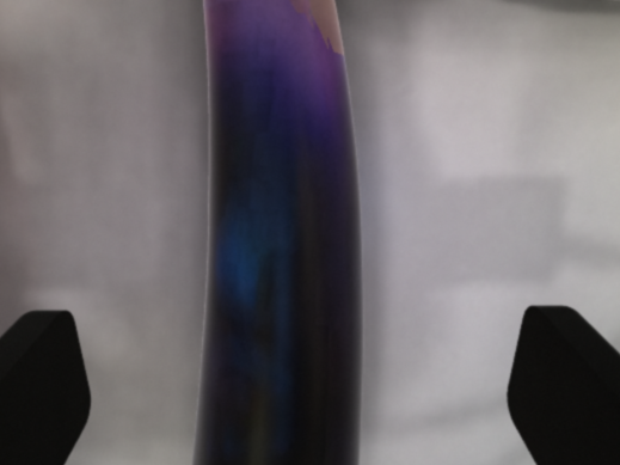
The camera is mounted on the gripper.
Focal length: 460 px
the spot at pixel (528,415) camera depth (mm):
72
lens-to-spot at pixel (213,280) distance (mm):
94
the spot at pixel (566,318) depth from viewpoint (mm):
66
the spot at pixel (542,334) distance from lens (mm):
67
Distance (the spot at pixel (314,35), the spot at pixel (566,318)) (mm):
63
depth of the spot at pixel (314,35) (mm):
85
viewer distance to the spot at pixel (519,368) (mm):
75
